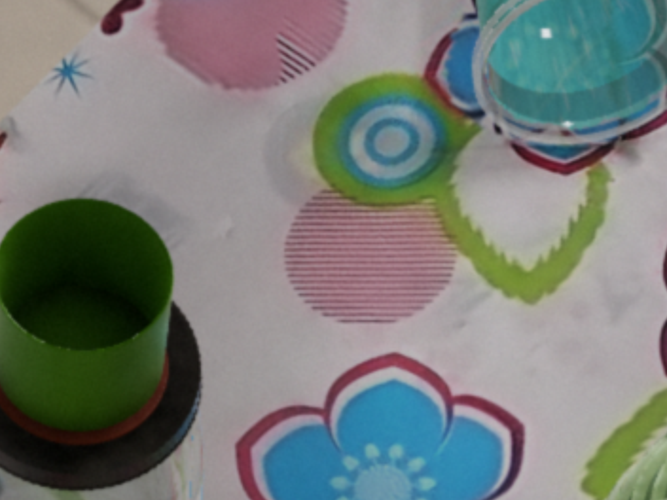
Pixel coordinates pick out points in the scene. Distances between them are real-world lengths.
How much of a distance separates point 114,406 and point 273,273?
0.709ft

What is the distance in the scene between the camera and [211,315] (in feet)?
5.913

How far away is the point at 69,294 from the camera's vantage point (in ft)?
5.364

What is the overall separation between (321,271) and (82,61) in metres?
0.113

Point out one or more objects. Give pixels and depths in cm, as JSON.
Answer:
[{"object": "small green cup", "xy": [48, 319], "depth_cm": 163.0}]

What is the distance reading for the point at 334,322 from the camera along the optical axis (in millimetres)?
1804

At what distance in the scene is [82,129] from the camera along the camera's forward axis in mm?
1837

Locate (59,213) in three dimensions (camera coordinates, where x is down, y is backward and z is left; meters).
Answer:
(-0.011, -1.602, 0.079)

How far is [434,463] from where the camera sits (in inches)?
70.03

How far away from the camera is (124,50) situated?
73.06 inches

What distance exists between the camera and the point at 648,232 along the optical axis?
6.004ft

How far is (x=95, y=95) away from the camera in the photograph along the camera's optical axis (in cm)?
184.5

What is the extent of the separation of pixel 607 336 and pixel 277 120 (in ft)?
0.442

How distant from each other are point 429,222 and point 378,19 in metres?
0.082

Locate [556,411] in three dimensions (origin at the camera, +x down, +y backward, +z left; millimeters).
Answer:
(53, -1792, -72)
